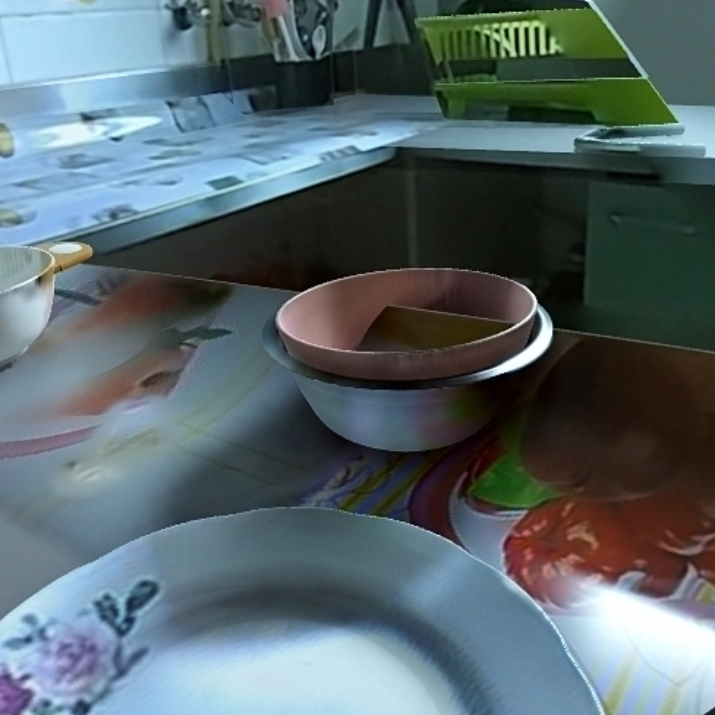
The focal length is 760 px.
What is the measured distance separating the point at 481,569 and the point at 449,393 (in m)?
0.072

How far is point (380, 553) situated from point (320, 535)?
2.1 centimetres

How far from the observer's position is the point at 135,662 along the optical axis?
0.720 feet

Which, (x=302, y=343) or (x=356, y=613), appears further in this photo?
(x=302, y=343)

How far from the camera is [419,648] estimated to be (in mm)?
215

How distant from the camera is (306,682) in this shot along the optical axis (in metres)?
0.213

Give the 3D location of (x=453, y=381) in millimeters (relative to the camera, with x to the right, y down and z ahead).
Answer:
(34, 8, 271)

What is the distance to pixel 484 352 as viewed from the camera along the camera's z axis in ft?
0.910

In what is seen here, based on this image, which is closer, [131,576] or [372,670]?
[372,670]

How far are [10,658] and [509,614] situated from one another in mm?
133

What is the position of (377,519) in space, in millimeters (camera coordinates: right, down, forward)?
(7, 51, 248)

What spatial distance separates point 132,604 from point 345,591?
0.202 ft

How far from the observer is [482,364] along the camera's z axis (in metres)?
0.281

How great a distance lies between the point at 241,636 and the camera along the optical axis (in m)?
0.228

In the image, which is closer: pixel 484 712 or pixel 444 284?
pixel 484 712

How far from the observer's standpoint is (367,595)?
23.0 centimetres

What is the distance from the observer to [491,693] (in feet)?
0.639

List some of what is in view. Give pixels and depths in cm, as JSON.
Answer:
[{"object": "silver steel bowl", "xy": [386, 424], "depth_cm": 29.0}]
